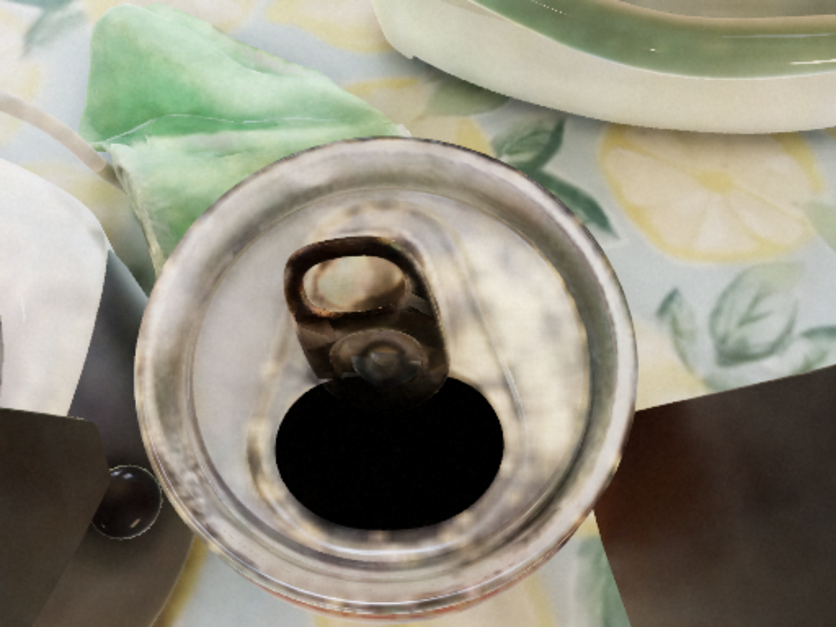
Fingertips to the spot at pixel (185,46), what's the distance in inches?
~7.5 inches
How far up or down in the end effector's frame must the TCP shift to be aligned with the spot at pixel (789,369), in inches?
Down by 2.4 inches
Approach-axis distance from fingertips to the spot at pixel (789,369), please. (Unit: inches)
~4.3 inches
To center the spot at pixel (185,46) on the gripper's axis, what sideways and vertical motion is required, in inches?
Left by 2.7 inches and up by 1.0 inches
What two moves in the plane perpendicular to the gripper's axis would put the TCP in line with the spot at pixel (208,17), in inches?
Left by 2.8 inches and up by 1.0 inches
